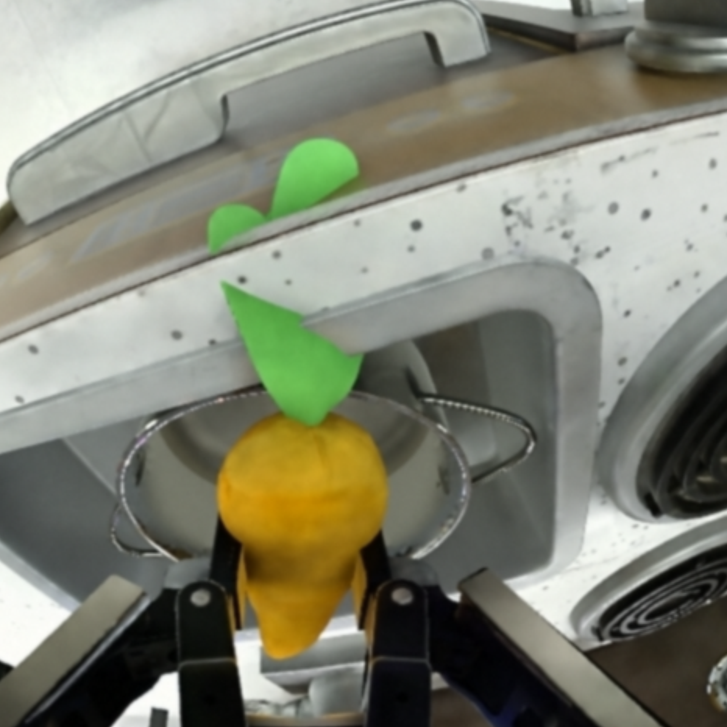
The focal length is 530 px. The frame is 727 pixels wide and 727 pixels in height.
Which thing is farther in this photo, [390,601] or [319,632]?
[319,632]

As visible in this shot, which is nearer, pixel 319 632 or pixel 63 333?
pixel 63 333

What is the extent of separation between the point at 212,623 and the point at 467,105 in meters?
0.162

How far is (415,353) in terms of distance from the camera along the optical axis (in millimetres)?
201

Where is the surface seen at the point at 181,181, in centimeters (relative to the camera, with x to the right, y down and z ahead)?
(-6.7, -6.9, 18.4)

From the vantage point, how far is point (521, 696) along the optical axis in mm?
96

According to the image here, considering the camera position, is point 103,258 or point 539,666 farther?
point 103,258

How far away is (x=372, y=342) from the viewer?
131mm

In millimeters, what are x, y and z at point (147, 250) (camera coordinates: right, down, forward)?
(-62, -33, 142)

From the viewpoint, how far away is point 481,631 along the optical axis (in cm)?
10.5

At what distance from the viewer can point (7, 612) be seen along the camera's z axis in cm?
23.9

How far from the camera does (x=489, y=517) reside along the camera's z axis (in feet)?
0.842

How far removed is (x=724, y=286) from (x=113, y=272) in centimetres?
17.9

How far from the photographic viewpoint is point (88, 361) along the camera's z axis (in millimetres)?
128

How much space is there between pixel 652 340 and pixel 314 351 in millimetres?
102

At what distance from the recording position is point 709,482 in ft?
0.604

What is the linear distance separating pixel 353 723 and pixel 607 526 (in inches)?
6.69
